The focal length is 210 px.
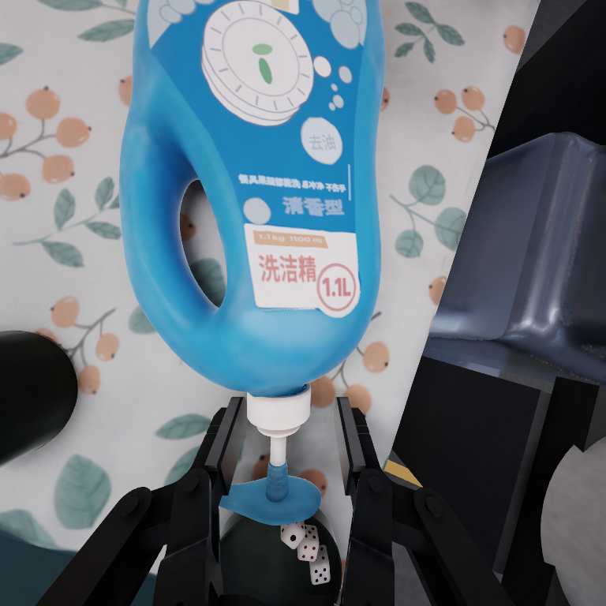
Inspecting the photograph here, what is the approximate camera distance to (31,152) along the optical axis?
0.14 meters

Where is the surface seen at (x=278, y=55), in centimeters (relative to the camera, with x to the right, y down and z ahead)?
(-1.1, -10.8, 9.4)

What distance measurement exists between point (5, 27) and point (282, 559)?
408mm

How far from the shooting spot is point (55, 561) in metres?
0.13

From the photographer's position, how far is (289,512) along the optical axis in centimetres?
10.9

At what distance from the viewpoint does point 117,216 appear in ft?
0.48

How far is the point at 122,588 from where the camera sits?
0.231 feet

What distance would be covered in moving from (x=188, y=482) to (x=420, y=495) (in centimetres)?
8.5

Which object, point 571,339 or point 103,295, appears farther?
point 571,339

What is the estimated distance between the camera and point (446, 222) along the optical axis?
167 mm

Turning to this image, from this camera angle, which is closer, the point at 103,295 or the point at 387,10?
the point at 103,295

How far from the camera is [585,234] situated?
22.2 centimetres

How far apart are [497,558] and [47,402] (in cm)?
32.2

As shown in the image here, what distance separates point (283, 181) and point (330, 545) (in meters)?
0.22

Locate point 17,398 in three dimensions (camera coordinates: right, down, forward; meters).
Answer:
(-0.145, 0.049, 0.109)

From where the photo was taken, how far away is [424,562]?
0.07 meters

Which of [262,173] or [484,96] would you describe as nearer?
[262,173]
